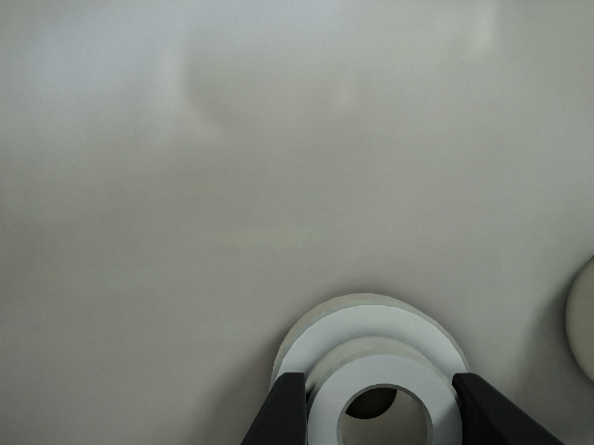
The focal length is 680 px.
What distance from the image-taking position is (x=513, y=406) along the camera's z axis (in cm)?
7.5

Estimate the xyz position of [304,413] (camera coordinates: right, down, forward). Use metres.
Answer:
(0.001, 0.021, 0.073)

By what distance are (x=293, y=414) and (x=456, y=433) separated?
2.2 cm

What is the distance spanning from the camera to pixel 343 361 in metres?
0.082

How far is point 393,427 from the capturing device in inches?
3.86

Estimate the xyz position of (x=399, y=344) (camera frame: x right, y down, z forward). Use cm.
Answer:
(1.3, 1.6, 8.8)

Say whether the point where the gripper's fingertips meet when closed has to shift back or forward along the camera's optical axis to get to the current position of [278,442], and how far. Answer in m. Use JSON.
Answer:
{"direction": "back", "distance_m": 0.025}

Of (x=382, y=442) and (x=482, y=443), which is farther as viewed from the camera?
(x=382, y=442)

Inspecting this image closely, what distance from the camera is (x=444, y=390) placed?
81 millimetres

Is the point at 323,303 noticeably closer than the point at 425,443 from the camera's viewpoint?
No

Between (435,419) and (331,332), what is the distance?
0.065ft

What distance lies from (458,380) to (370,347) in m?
0.012

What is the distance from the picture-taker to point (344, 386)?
0.267 feet

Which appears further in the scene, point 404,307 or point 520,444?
point 404,307

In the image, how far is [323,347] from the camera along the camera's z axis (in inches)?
3.73

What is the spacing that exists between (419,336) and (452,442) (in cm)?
1.7

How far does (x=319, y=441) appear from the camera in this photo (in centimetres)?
8.1

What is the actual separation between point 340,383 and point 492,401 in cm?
1.7

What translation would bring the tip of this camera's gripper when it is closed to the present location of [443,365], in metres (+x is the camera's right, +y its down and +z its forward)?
(0.010, -0.005, 0.004)

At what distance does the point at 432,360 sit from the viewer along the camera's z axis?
0.311 ft

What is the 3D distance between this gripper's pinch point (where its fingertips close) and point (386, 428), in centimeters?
1.1

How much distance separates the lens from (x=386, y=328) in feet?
0.311

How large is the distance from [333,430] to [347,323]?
0.018 metres

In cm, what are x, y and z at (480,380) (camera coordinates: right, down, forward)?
(2.2, 1.9, 8.3)
